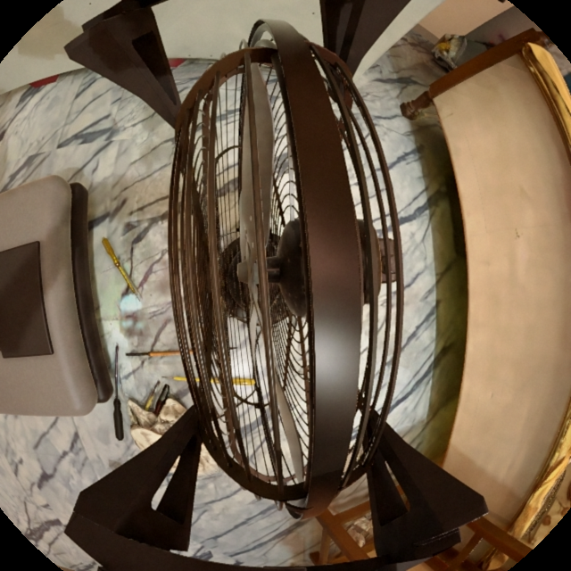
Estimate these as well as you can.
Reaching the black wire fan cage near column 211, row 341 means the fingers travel 4.9 centimetres to the left, 0.2 centimetres up and 5.6 centimetres forward.
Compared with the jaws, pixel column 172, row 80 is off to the left.
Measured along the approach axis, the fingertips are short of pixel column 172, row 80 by 5.7 centimetres.
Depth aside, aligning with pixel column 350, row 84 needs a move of 2.4 centimetres to the right and 14.1 centimetres up.
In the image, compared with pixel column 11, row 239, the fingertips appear lower.
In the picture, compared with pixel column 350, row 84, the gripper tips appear lower.
